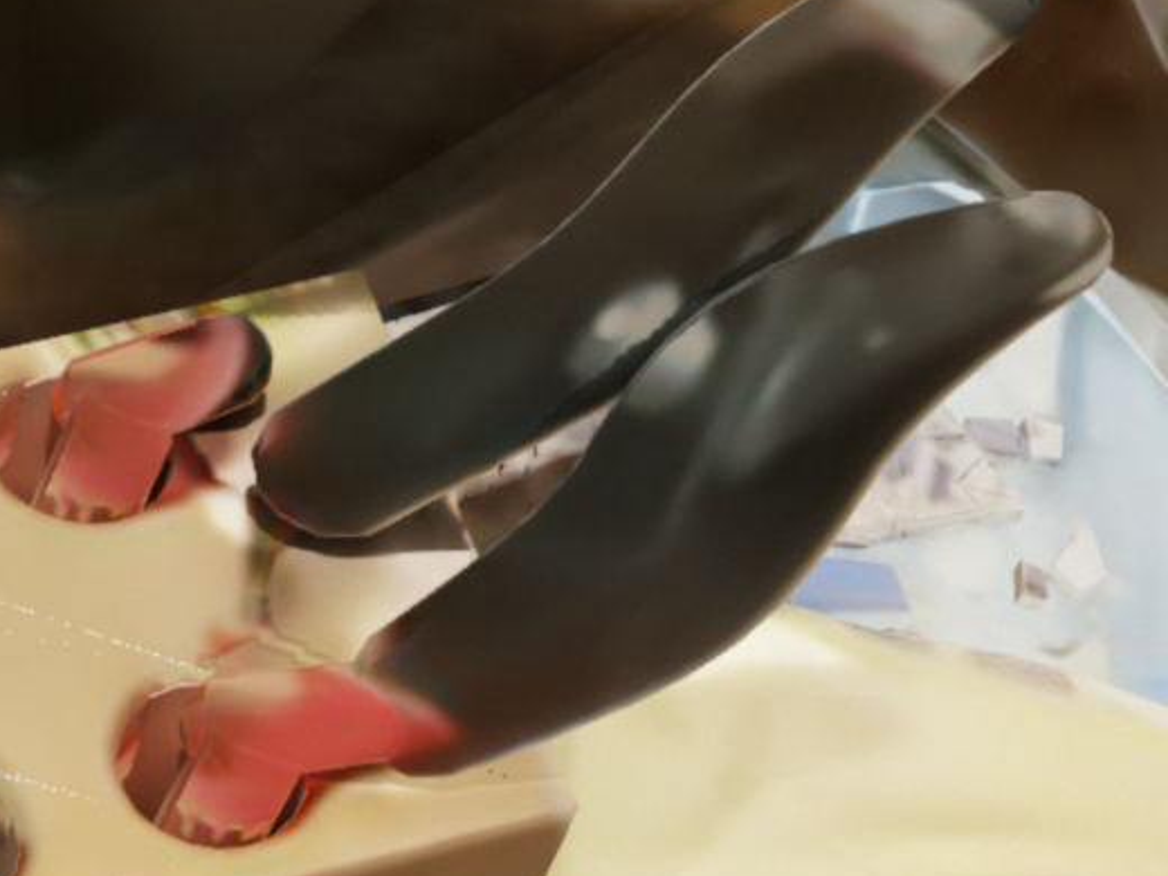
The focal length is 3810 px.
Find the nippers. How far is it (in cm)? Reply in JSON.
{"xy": [710, 412], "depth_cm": 39.7}
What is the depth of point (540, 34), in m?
0.457
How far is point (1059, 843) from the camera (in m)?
0.482
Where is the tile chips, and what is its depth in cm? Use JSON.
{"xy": [949, 436], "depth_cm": 56.1}
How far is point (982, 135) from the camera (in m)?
0.582
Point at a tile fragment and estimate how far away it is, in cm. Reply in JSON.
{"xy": [1070, 571], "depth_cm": 55.0}
